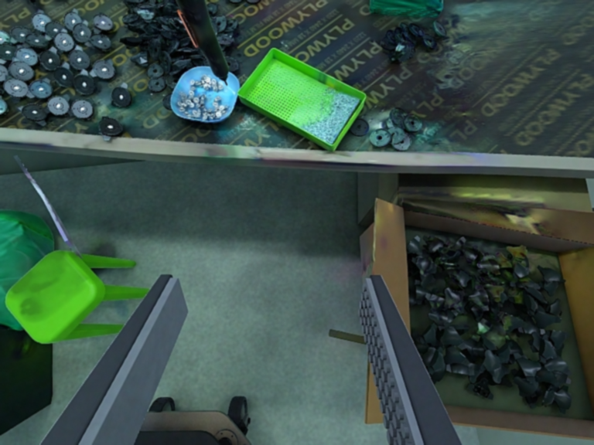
**How far is the lime stool located at (62, 290) from where the picture was taken (centimeters)? Answer in a sentence.**
From the lens, the lime stool located at (62, 290) is about 85.8 centimeters away.

**Less than 40 centimeters from the camera: is that where the silver inserts located at (186, 101) is? (yes/no)**
no

**distance camera the blue bowl located at (184, 83)
(Unit: centimeters) Answer in a sentence.**
The blue bowl located at (184, 83) has a depth from the camera of 65.3 centimeters.

**What's the as-the-crow-flies distance from the lime stool located at (62, 290) to the blue bowl located at (184, 83) (centimeters)? Answer in a sentence.**
The direct distance between the lime stool located at (62, 290) and the blue bowl located at (184, 83) works out to 72.3 centimeters.

**Please give distance of the green tray located at (297, 79) from the spot at pixel (227, 32). (Unit: centimeters) Answer in a sentence.**
The green tray located at (297, 79) and the spot at pixel (227, 32) are 22.3 centimeters apart.

**For this image, determine the depth of the green tray located at (297, 79). (Unit: centimeters) Answer in a sentence.**
The distance from the camera to the green tray located at (297, 79) is 65.7 centimeters.

**Which one is closer up, the spot at pixel (323, 89) or the spot at pixel (107, 253)? Answer in a sentence.**
Comparing the spot at pixel (323, 89) with the spot at pixel (107, 253), the nearer to the camera is the spot at pixel (323, 89).

**Let me know whether the spot at pixel (283, 6) is farther from the camera than 50 centimeters. (yes/no)**
yes

